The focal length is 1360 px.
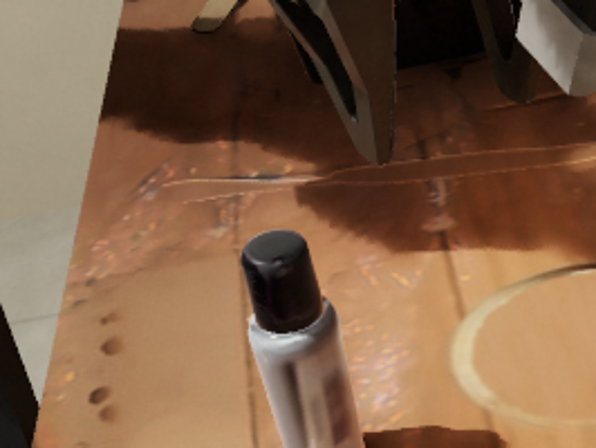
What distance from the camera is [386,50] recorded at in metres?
0.38

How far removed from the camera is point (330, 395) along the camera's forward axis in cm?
43.5

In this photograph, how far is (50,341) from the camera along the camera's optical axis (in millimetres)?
2028

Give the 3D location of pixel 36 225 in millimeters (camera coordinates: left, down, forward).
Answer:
(443, 1, 2333)

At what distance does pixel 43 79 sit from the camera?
2.23 metres

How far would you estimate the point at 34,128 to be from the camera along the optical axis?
2279 millimetres

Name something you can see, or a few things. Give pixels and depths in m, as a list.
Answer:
- small bottle [294, 375]: 0.427 m
- light tan wooden slab [211, 10]: 0.814 m

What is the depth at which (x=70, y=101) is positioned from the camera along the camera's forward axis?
2255mm

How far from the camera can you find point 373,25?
371mm

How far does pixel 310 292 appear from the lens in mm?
421
